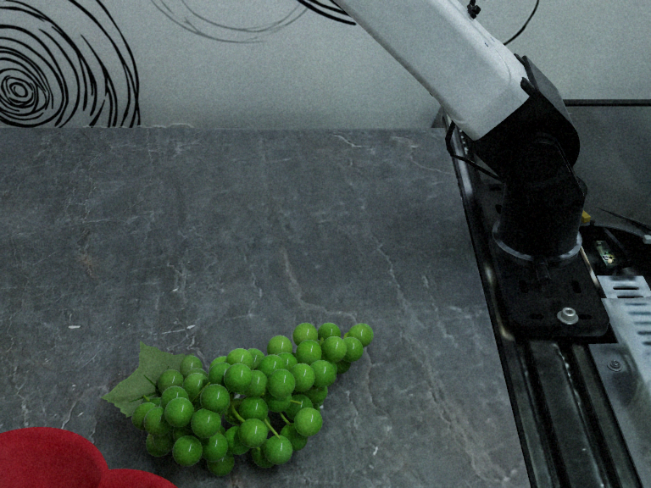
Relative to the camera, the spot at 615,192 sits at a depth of 0.67 m.
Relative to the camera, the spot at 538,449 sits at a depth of 0.44 m.
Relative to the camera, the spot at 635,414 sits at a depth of 0.45 m.
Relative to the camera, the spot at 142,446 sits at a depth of 0.45 m.
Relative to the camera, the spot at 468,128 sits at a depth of 0.50 m.
